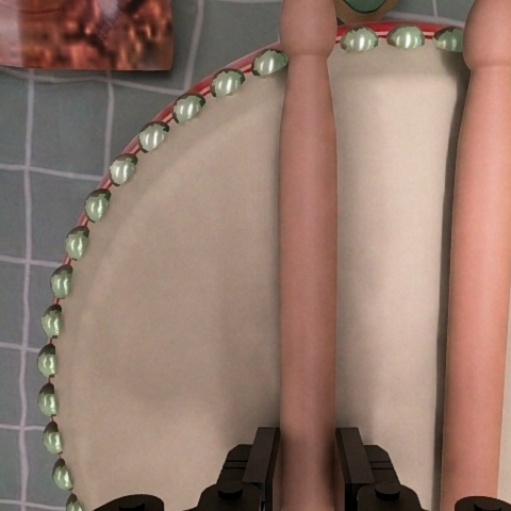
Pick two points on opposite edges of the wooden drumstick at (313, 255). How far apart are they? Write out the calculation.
Physical span ≈ 1.5 cm
Opposite edges: (279, 255), (337, 255)
Span in pixels = 337 - 279 = 58 px
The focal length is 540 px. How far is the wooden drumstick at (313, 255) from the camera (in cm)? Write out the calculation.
Distance = focal length · physical span / span in pixels = 540 · 1.5 / 58 = 14.0 cm
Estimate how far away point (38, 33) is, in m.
0.247
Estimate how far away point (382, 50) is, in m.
0.147
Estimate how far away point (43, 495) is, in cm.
31.3
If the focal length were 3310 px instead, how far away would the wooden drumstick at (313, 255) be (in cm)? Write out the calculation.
Distance = focal length · physical span / span in pixels = 3310 · 1.5 / 58 = 85.6 cm
